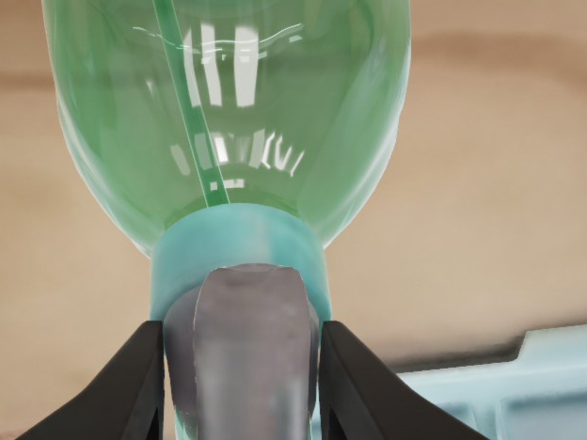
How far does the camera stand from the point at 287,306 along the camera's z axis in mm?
117

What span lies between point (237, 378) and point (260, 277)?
14mm

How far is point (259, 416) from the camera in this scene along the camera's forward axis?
11.9 centimetres

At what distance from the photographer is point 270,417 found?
11.9cm

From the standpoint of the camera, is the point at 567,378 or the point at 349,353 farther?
the point at 567,378

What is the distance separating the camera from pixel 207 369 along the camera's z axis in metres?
0.118

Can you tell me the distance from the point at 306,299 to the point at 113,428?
29mm

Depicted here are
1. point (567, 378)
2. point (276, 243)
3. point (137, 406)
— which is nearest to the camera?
point (137, 406)

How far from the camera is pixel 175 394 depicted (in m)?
0.139

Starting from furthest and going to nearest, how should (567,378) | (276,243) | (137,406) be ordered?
(567,378) → (276,243) → (137,406)

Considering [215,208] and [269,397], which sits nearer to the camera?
[269,397]

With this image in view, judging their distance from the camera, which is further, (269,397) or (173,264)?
(173,264)

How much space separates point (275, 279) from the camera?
0.373 ft

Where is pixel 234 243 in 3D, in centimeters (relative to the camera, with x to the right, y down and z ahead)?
(-0.9, 0.4, 14.6)

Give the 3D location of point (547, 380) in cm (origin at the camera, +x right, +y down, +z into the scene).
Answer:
(11.5, 7.3, 42.9)

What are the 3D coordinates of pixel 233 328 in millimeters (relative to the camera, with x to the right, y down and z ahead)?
(-8, 14, 117)

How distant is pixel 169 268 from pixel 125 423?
4.5 centimetres

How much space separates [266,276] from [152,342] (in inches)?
1.20

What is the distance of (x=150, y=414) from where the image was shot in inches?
5.07

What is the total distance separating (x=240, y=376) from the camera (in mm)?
118

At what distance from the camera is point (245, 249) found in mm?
145

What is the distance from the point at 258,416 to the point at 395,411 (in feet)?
0.060
